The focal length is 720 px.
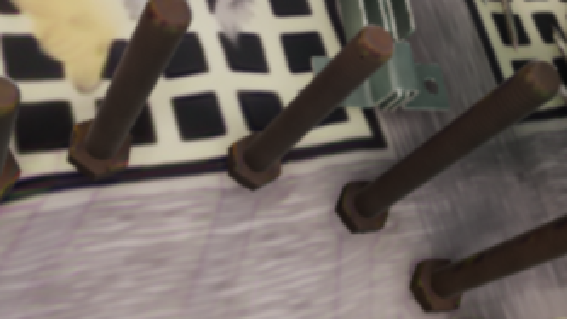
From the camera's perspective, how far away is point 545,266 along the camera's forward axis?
0.231m

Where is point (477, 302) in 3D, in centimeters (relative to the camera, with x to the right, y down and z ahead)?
(5.9, 4.3, 21.7)

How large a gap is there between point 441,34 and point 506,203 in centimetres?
6.4

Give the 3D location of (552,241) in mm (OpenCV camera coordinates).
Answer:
(61, 18, 161)

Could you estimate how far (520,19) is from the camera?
26.8 cm

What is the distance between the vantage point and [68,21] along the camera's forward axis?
0.200m

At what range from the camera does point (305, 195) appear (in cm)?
20.9

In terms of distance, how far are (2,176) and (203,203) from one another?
50 mm

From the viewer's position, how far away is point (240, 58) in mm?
217

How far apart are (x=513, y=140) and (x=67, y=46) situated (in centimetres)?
14.9

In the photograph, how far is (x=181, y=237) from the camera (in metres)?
0.190

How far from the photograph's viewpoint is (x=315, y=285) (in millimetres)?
199

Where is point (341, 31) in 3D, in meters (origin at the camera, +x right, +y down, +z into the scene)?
(0.019, -0.042, 0.235)

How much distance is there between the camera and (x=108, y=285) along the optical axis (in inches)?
7.04

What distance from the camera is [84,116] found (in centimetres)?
19.2
